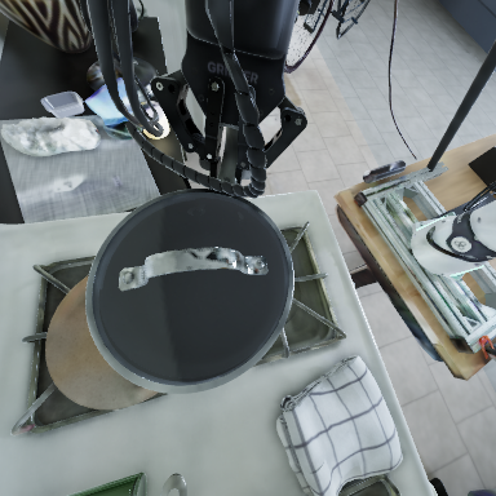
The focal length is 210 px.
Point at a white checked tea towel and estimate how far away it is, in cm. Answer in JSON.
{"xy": [362, 438], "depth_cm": 26.5}
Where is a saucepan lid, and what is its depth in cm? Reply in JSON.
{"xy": [145, 300], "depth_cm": 15.8}
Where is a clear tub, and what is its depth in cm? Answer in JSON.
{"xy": [62, 110], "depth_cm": 58.5}
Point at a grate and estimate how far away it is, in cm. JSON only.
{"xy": [85, 416], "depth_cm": 26.1}
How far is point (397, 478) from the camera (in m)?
0.292
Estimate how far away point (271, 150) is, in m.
0.193
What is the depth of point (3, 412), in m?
0.257
